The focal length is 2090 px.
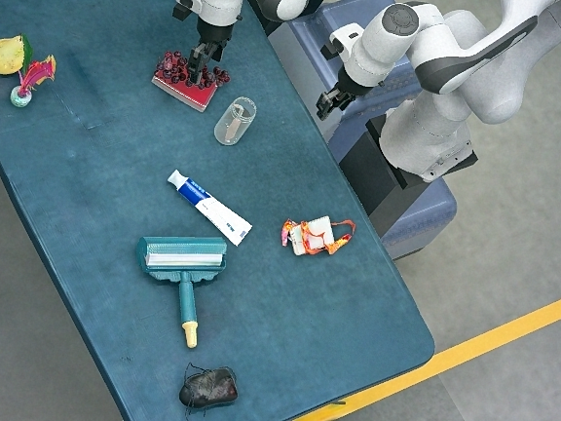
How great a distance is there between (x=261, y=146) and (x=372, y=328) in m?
0.46

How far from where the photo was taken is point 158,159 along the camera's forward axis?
4.31 metres

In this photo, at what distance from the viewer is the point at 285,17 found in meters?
4.13

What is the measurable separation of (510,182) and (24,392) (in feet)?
5.07

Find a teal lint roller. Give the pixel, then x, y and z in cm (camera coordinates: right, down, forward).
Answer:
(186, 263), at (-18.8, 10.6, 418.0)

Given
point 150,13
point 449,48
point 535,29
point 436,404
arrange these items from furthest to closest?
point 436,404, point 150,13, point 535,29, point 449,48

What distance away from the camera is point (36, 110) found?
4257 mm

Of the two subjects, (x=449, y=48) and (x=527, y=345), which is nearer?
(x=449, y=48)

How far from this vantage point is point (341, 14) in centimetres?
464.4

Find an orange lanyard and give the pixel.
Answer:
(305, 232)

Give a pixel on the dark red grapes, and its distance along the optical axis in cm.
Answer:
(179,67), 438.2 cm

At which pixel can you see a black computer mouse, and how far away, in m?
(211, 392), 4.062 m

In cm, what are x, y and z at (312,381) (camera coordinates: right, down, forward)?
(6.4, 34.4, 420.3)

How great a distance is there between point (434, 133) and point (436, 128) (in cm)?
1.8

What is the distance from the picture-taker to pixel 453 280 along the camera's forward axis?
17.715 feet

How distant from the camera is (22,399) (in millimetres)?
4780

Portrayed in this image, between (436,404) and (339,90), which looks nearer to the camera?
(339,90)

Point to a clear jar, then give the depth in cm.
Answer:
[235,126], 432.6 cm

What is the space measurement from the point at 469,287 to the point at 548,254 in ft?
0.92

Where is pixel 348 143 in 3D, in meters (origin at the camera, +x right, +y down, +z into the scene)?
(0.156, -0.154, 4.822)

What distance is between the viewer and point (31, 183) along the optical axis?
4.17 metres

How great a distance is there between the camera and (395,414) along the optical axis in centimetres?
514.1
